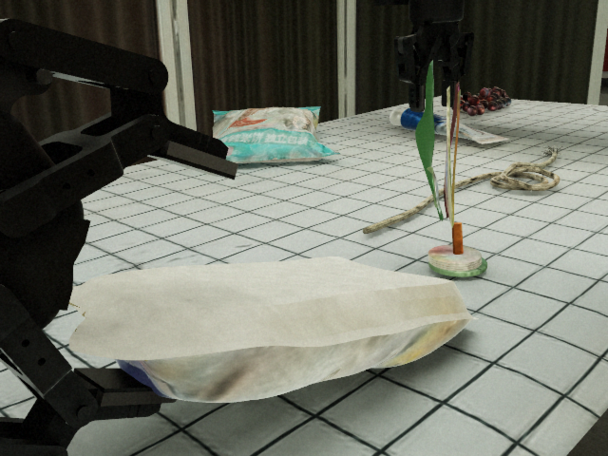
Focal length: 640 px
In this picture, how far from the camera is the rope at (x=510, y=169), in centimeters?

67.3

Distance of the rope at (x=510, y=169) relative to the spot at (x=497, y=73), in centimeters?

95.3

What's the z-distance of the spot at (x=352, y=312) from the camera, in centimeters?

28.3

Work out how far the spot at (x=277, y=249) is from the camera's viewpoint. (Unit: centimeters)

51.5

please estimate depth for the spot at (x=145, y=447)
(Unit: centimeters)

28.4

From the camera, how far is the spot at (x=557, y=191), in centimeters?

64.8

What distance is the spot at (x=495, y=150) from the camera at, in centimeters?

83.6

